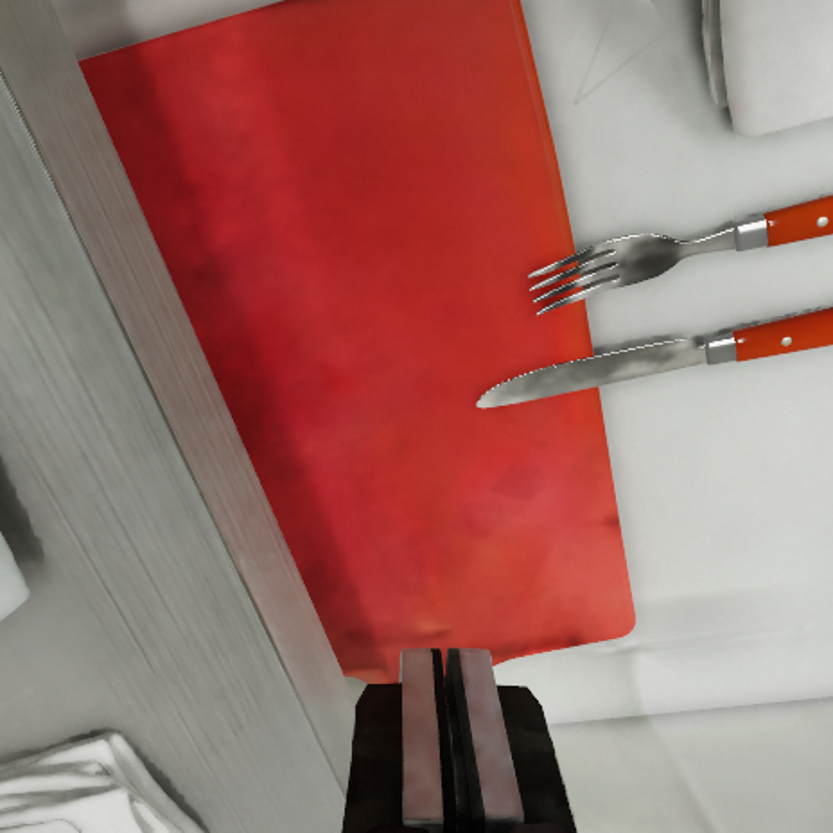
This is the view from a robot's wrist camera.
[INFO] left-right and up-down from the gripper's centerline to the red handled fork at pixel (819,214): right by 17.6 cm; up by 5.6 cm
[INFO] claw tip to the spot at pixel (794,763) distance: 44.2 cm
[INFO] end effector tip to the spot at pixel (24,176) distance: 15.8 cm
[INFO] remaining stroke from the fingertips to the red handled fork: 24.5 cm
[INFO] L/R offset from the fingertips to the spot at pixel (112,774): left by 10.9 cm
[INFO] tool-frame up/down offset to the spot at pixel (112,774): down by 13.5 cm
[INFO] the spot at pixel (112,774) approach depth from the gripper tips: 13.4 cm
